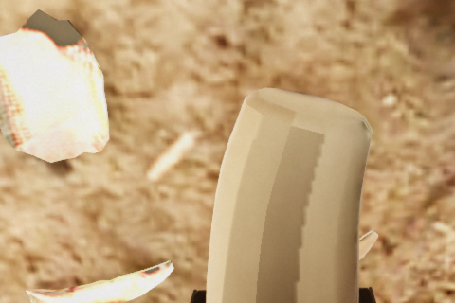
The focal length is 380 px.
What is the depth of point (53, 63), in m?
0.122
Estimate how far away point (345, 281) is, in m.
0.102
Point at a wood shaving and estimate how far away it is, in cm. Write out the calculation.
Location: (31, 72)
Edge pixels: (11, 34), (83, 152)
Span in pixels = sqrt((83 - 11)^2 + (152 - 34)^2) = 138 px
True span ≈ 4.4 cm
Depth = focal length * true span / span in pixels = 380 * 4.4 / 138 = 12.1 cm
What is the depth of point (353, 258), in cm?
10.4
